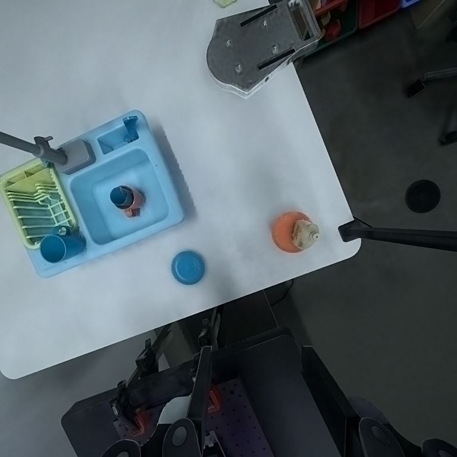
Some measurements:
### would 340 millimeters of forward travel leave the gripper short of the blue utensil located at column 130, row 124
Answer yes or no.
no

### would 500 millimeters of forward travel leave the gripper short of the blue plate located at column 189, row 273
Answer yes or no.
no

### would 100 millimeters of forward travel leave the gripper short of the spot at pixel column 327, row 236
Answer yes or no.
yes

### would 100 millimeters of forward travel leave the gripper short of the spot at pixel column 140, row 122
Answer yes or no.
yes

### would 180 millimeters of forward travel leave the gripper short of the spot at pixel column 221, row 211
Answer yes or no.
yes

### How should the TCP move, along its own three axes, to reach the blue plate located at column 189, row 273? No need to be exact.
In the end effector's own frame, reaching the blue plate located at column 189, row 273 takes a move of 13 centimeters to the left, 6 centimeters down and 32 centimeters forward.

